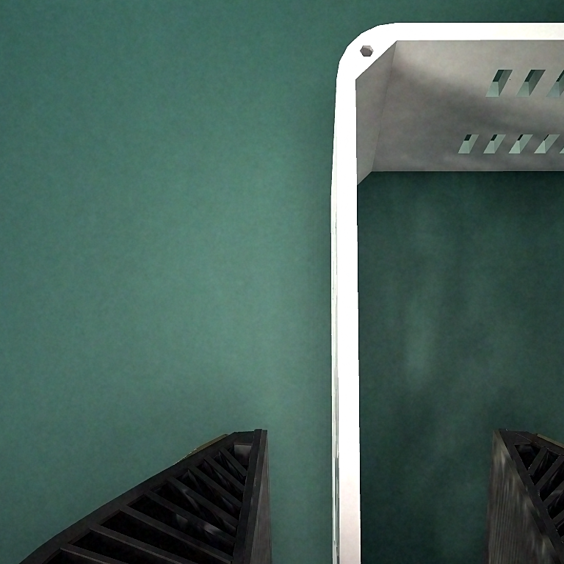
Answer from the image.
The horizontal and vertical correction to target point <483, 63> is 22 mm to the right and 62 mm up.
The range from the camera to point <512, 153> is 158 mm.
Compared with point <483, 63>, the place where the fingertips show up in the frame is lower.
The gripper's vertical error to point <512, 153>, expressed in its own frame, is 45 mm up.
